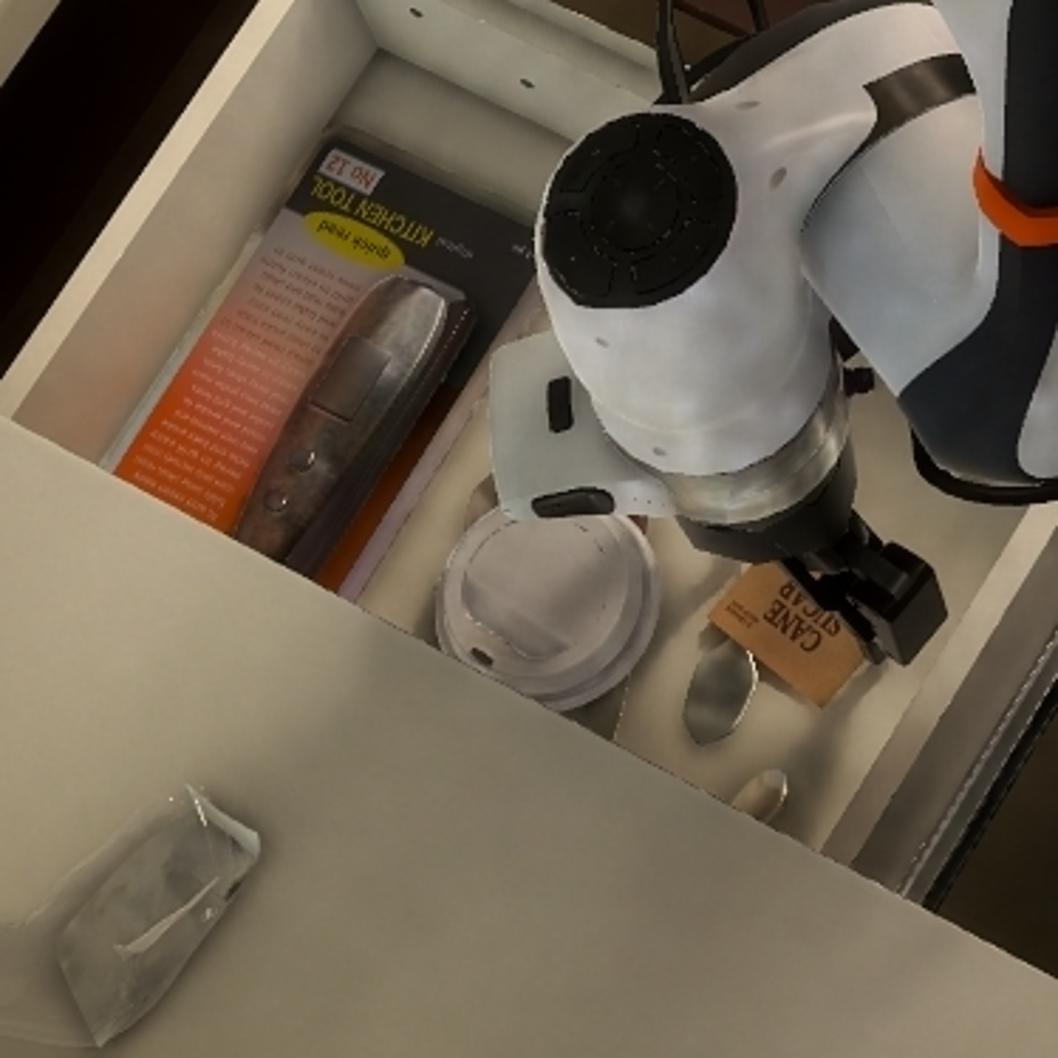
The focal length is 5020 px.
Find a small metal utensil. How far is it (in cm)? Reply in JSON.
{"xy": [714, 697], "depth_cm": 197.5}
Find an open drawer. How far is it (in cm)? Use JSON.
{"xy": [471, 26], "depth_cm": 203.4}
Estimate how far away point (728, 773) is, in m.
1.964
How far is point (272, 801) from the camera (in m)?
1.827
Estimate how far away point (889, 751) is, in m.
1.864
